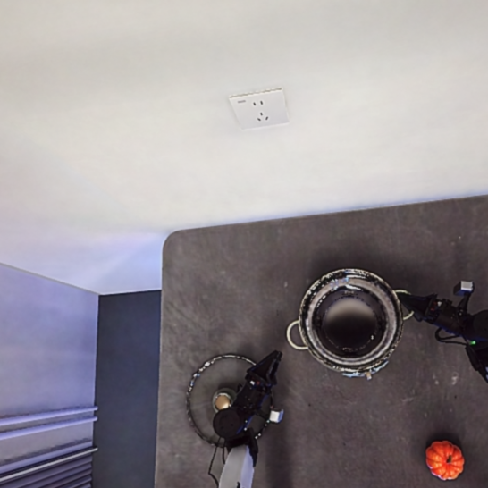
Input: How wide does the hand have to open to take the orange pumpkin?
A. 4.5 cm
B. 8.0 cm
Output: B.
